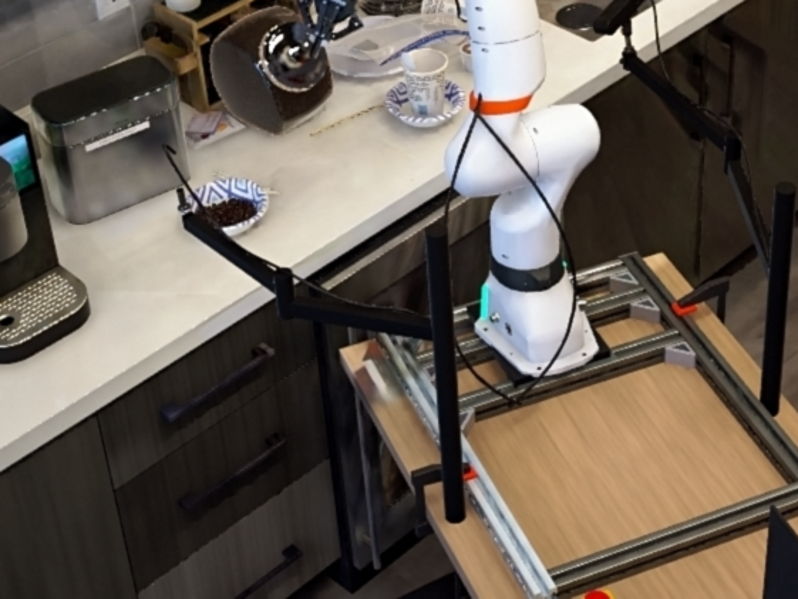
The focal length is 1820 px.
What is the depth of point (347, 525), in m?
3.479
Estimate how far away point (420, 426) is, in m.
2.888
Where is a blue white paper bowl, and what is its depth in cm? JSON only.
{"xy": [400, 101], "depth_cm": 344.8}
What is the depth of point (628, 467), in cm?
280.0
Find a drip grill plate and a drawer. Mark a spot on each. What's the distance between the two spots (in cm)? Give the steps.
Drip grill plate: pixel (32, 309), depth ≈ 294.2 cm
Drawer: pixel (279, 441), depth ≈ 321.8 cm
Gap across the image ≈ 44.7 cm
Depth gap = 321.8 − 294.2 = 27.6 cm
Distance = √(gap across the image² + depth gap²) = √(44.7² + 27.6²) = 52.5 cm
